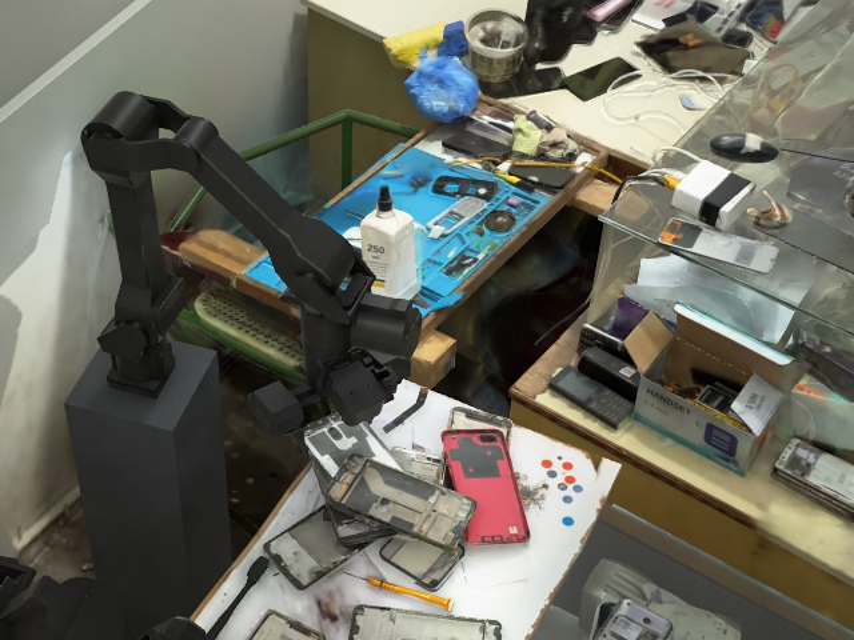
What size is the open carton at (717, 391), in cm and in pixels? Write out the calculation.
Actual size ≈ 24.3 cm
Endpoints: (623, 345), (775, 420)
Apparent size = √((775 - 623)² + (420 - 345)²) = 169 px
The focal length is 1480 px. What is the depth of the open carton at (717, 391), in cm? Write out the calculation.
Distance from the camera = focal length · actual size / apparent size = 1480 · 24.3 / 169 = 212.8 cm
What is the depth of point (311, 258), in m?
1.534
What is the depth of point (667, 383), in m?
2.190
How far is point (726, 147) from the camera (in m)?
2.276
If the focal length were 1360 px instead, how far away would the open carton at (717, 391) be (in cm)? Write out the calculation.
Distance from the camera = focal length · actual size / apparent size = 1360 · 24.3 / 169 = 195.6 cm
